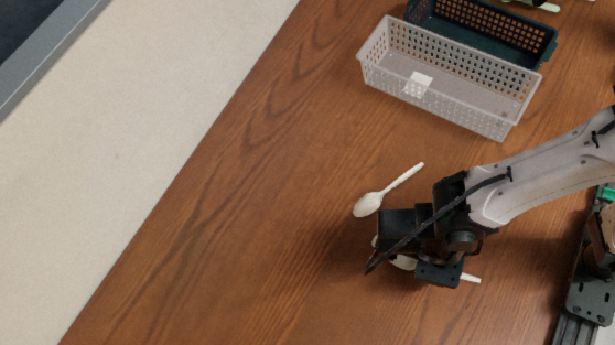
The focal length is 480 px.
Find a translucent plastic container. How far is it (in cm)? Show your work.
Pixel: (476, 101)
Edges: (363, 43), (524, 110)
Apparent size = √((524 - 363)² + (110 - 43)²) = 174 px
True size ≈ 34.8 cm
Depth = focal length × true size / apparent size = 480 × 34.8 / 174 = 96.0 cm
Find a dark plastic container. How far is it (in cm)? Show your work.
Pixel: (483, 42)
Edges: (472, 47), (490, 2)
Apparent size = √((490 - 472)² + (47 - 2)²) = 48 px
True size ≈ 10.0 cm
Depth = focal length × true size / apparent size = 480 × 10.0 / 48 = 100.0 cm
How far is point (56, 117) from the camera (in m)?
0.655
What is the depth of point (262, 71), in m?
1.061
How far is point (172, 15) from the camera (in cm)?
78.4
